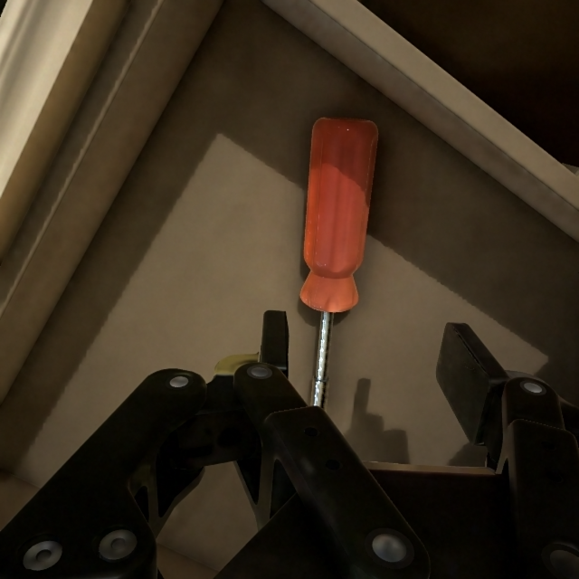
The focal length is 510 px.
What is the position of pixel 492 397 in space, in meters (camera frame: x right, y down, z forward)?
(0.053, 0.028, 0.132)

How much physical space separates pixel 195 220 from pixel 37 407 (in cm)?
15.6

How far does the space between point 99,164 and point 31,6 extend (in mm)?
67

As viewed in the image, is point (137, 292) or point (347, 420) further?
point (347, 420)

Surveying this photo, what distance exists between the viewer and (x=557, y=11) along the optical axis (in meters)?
0.325

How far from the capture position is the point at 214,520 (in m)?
0.342

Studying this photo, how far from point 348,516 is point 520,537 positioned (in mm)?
26

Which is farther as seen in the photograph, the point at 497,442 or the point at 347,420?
the point at 347,420

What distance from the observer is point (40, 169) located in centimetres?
16.4

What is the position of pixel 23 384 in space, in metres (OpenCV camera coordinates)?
(-0.159, 0.056, 0.301)

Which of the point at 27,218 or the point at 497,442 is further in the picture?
the point at 27,218

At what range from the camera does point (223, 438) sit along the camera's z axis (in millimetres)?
118

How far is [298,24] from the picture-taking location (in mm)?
218

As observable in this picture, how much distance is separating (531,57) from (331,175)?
30.1 cm

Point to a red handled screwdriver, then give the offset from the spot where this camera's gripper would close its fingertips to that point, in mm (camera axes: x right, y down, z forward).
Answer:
(339, 190), offset (-2, -62, 59)

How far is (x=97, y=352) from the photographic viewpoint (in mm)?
294

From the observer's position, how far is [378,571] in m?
0.067

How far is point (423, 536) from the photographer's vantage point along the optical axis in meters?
0.080
